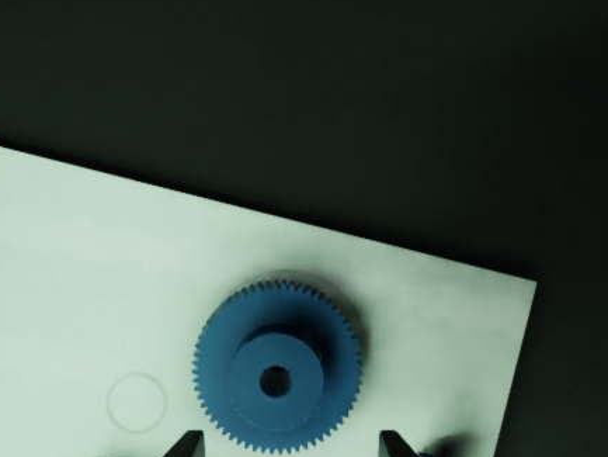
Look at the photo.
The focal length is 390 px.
what is distance of pixel [128, 138] to the camera
0.157 m
what is distance of pixel [62, 124] to the camera
0.156 m
what is distance of pixel [207, 82] to the camera
0.157 m
what is distance of pixel [157, 145] to the camera
0.157 m
what is distance of pixel [98, 318] to the camera
0.152 m
what is distance of pixel [478, 318] to the camera
0.155 m
distance from pixel [157, 145] to pixel [128, 138]?
0.012 m
Would pixel [156, 227] be more than 0.25 m from the camera in this shot? Answer yes or no.
no
